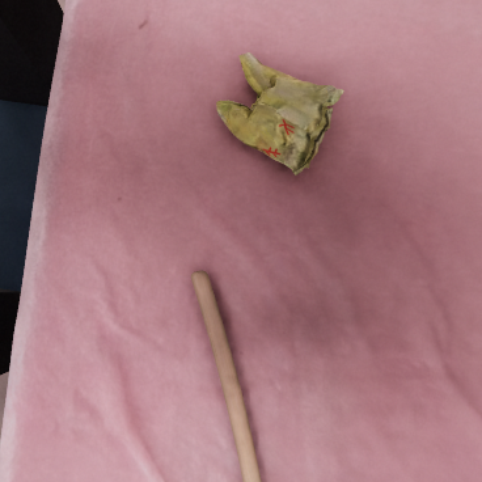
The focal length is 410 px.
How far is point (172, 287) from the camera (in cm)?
37.5
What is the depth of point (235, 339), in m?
0.369
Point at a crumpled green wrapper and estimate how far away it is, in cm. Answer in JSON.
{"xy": [291, 109], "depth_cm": 36.0}
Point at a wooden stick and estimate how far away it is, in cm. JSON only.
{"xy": [202, 282], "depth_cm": 36.0}
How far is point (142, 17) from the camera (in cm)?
40.7
